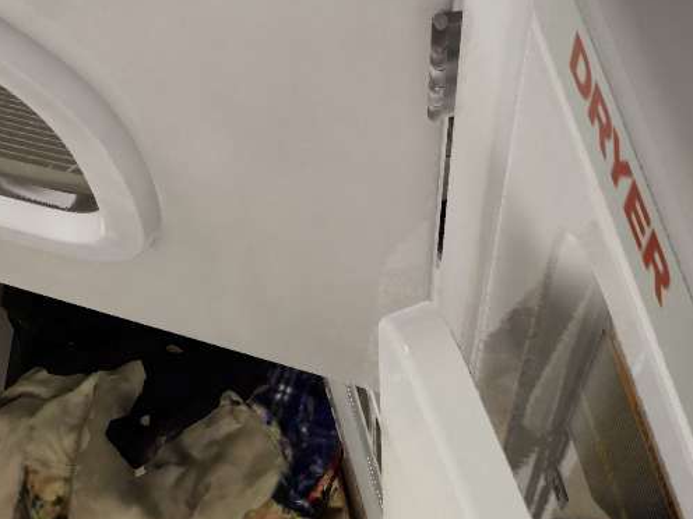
Q1. Pixel [250, 409] and the crumpled cloth at pixel [39, 482]: distance (inches)?
A1. 12.0 inches.

Q2. Pixel [185, 341] and pixel [438, 221]: distance (inches)?
A2. 59.2 inches.

Q3. Pixel [590, 382] and pixel [132, 7]: distance (inches)?
A3. 7.6 inches.

Q4. Pixel [249, 18] and pixel [309, 257]: distance (inches)?
A4. 7.8 inches.

Q5. Which is closest to the camera between the crumpled cloth at pixel [39, 482] and pixel [590, 382]?
A5. Pixel [590, 382].

Q6. From the camera, how far is pixel [438, 221] (inches)?
A6. 23.9 inches.

Q7. How far away from the viewer does pixel [249, 18] sit (inches)?
A7. 19.2 inches.

Q8. Looking at this photo, what's the depth of pixel [185, 341] (inches)?
A8. 82.0 inches.

